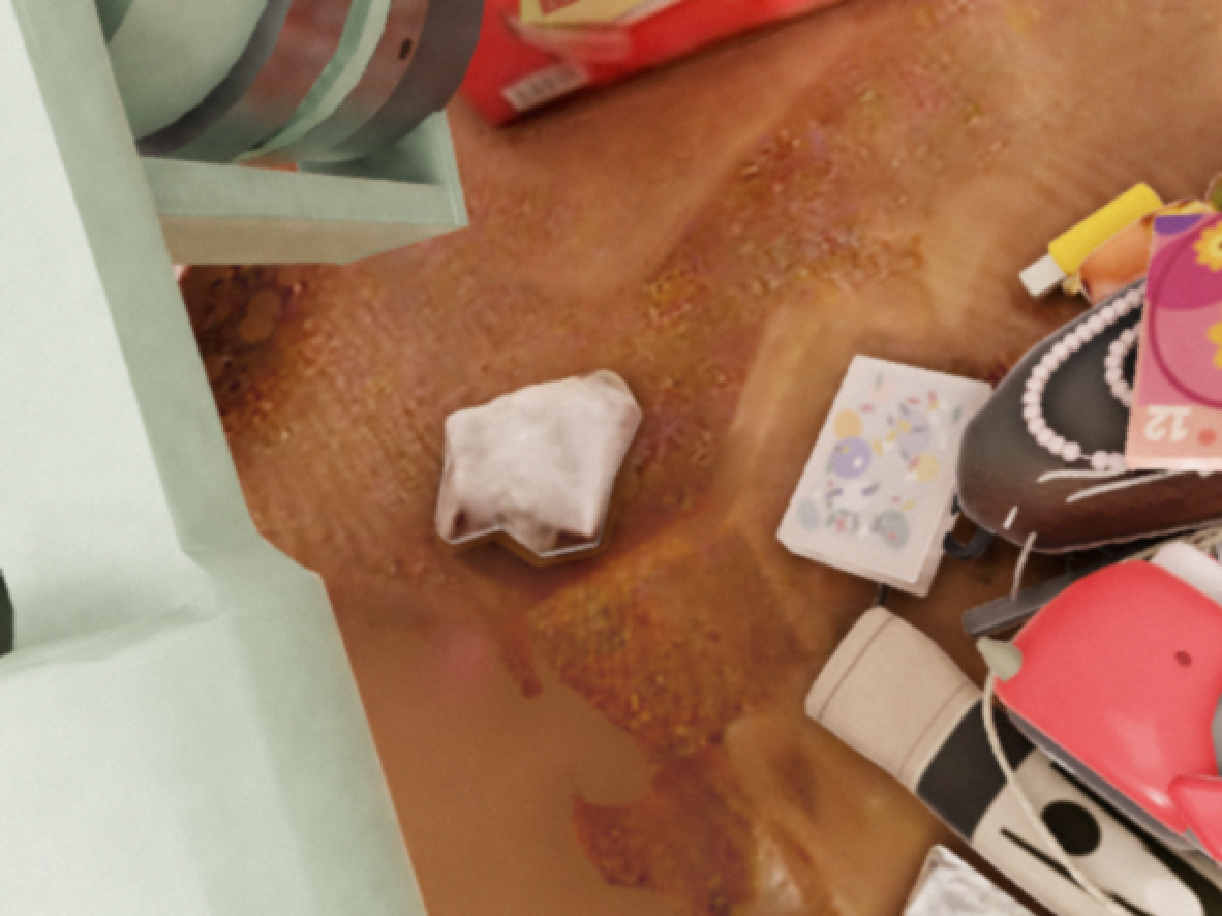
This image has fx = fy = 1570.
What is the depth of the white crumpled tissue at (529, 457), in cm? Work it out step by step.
True span ≈ 7.1 cm
Edge pixels: (444, 449), (618, 467)
Span in pixels = sqrt((618 - 444)^2 + (467 - 449)^2) = 175 px
Distance from the camera = focal length * true span / span in pixels = 1570 * 7.1 / 175 = 63.7 cm
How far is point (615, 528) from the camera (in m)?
0.61
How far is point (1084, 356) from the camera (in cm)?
50.9
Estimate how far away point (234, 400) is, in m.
0.69
